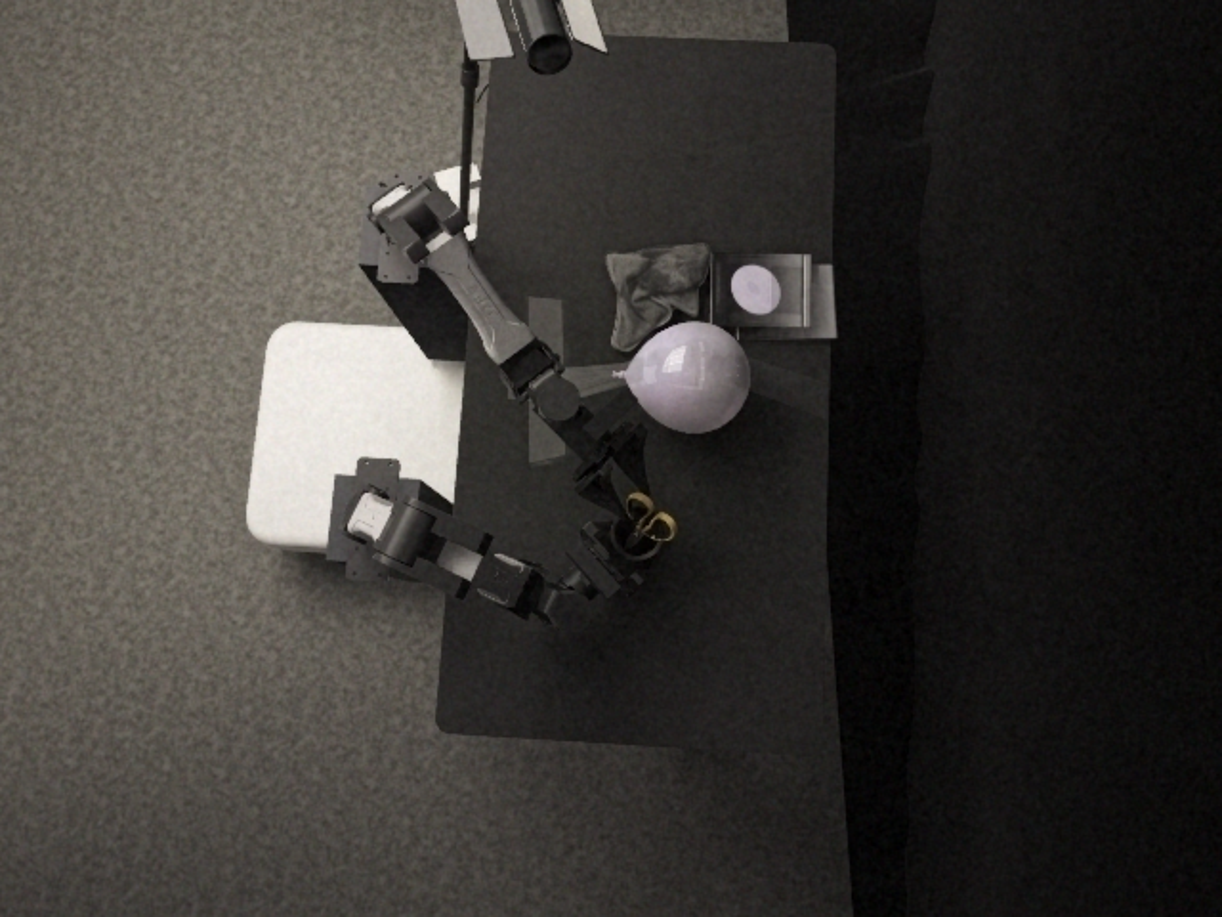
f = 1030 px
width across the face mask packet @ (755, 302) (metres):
0.15
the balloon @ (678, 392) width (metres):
0.17
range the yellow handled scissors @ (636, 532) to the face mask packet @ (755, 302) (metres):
0.44
